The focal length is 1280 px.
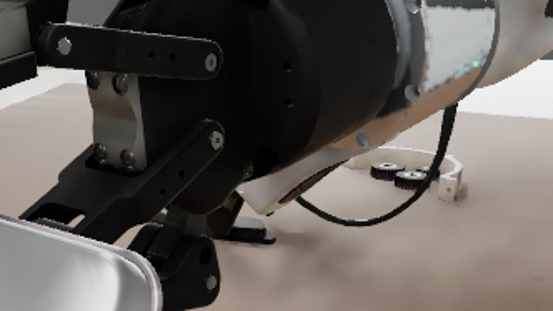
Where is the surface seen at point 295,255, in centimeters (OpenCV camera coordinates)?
(1.4, 7.5, 95.0)

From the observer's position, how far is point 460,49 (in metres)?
0.451

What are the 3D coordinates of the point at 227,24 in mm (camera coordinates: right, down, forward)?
(-15, -41, 397)

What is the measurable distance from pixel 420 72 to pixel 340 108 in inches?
1.61

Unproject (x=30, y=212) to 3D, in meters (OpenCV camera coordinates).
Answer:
(-0.072, 0.017, 0.374)

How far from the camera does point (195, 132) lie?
389 millimetres

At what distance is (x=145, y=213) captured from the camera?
0.374 metres

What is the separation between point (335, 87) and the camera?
404mm

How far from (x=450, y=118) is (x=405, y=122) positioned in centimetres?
42.0

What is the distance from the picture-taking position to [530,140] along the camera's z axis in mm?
1371

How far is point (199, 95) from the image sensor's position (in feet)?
1.286

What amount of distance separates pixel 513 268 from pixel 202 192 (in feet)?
1.889

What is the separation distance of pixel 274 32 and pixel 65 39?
0.263 ft

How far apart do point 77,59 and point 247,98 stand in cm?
7.9

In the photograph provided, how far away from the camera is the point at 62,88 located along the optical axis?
156.6 centimetres

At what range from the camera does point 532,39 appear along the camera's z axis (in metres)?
0.502

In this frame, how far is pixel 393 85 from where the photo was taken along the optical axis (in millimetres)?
447
